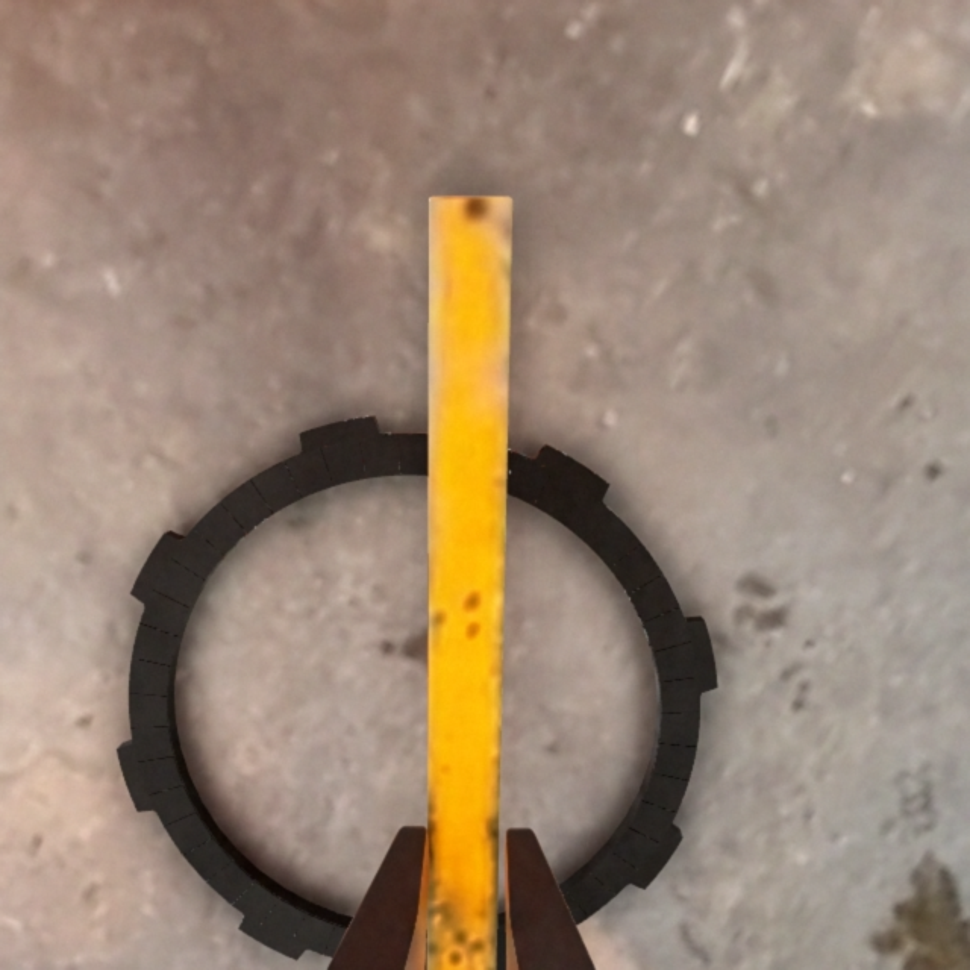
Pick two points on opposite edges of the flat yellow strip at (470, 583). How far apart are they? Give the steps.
Actual size ≈ 1.1 cm
Edges: (427, 583), (504, 583)
Size in pixels = 504 - 427 = 77 px
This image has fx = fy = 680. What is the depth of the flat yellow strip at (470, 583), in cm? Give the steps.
Distance from the camera = focal length * actual size / size in pixels = 680 * 1.1 / 77 = 9.7 cm
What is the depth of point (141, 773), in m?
0.14
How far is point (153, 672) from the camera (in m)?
0.14
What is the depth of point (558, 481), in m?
0.13
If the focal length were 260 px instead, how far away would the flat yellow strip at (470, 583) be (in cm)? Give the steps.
Distance from the camera = focal length * actual size / size in pixels = 260 * 1.1 / 77 = 3.7 cm
